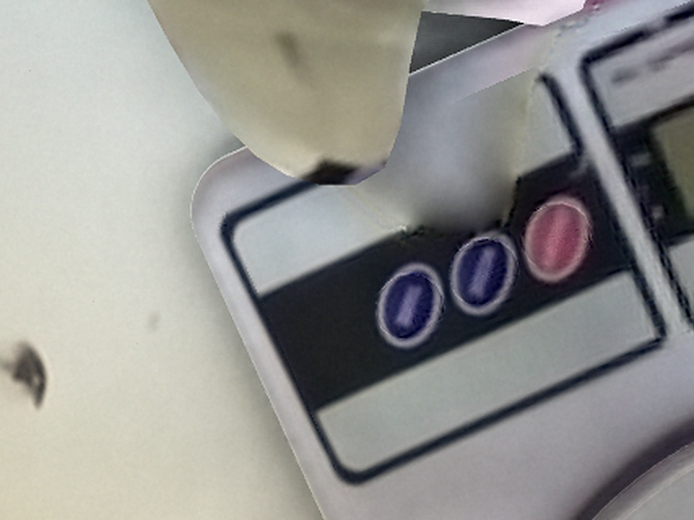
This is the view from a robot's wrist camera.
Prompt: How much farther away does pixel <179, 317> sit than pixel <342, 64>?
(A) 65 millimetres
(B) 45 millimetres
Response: (A)

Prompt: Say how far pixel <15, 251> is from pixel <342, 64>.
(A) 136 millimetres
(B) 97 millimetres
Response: (B)

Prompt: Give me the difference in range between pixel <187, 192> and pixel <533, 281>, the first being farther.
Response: 23 millimetres.

